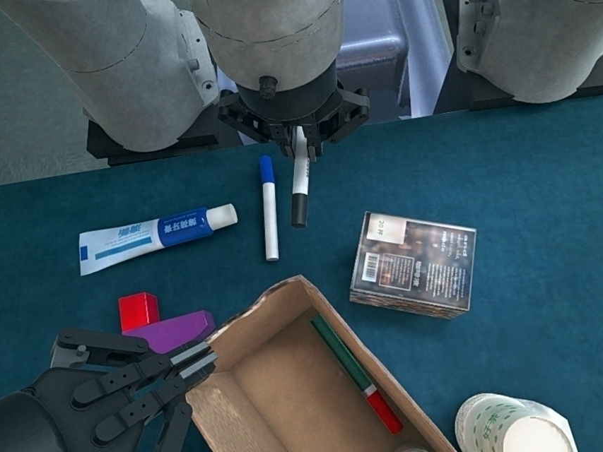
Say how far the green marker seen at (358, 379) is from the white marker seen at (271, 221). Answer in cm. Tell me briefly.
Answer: 20 centimetres
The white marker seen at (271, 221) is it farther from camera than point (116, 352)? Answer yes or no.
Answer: yes
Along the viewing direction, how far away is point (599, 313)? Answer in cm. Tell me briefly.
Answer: Depth: 47 centimetres.
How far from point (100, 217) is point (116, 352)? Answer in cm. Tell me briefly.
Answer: Best guess: 31 centimetres.
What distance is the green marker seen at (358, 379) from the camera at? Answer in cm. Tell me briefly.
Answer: Maybe 46 centimetres.
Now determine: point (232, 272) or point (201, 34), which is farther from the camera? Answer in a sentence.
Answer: The farther one is point (201, 34).
